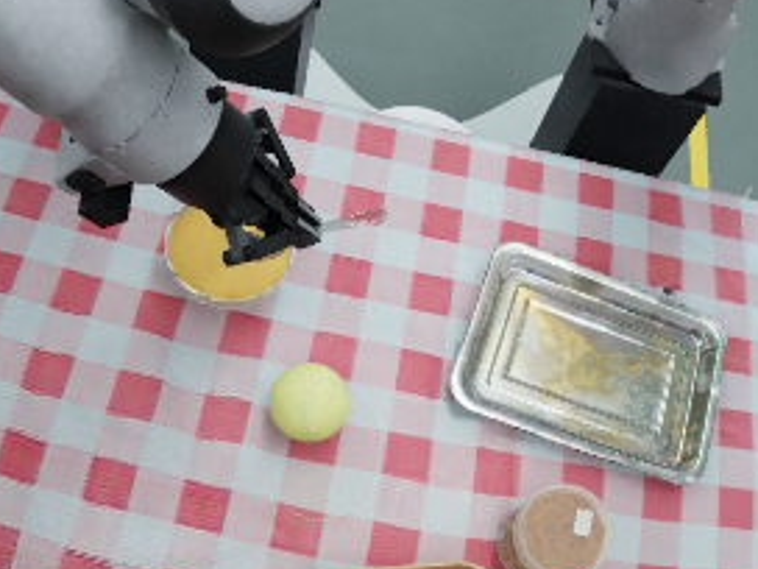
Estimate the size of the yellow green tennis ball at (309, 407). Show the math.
Actual size ≈ 6.4 cm
Edges: (309, 363), (309, 440)
Size in the image = 440 - 363 = 77 px
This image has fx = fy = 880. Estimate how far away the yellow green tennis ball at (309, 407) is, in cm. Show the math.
Distance from the camera = focal length * actual size / size in the image = 880 * 6.4 / 77 = 73.1 cm
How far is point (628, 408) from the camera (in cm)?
78.2
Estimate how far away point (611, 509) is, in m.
0.72
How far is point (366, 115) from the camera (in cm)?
92.7
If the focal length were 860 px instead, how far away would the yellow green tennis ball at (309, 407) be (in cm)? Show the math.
Distance from the camera = focal length * actual size / size in the image = 860 * 6.4 / 77 = 71.5 cm
